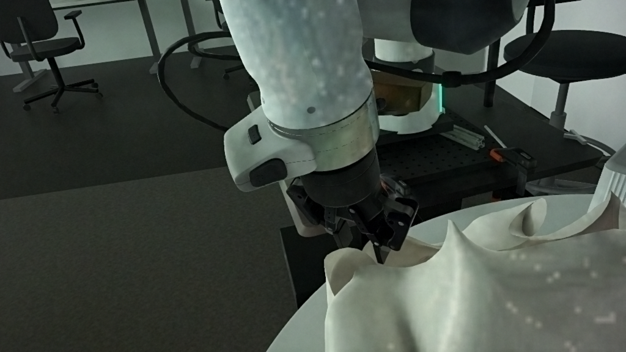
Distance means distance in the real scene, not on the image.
The distance separating the spot at pixel column 525, row 220 and the spot at pixel column 551, row 19 is roughly 24.4cm.
The spot at pixel column 560, row 57 sits 140.7cm from the camera.
The z-distance from the camera to the spot at pixel column 525, row 220 is 48.5cm.
Looking at the spot at pixel column 592, row 225 and the spot at pixel column 528, row 65, what sits nearer the lens is the spot at pixel column 592, row 225.
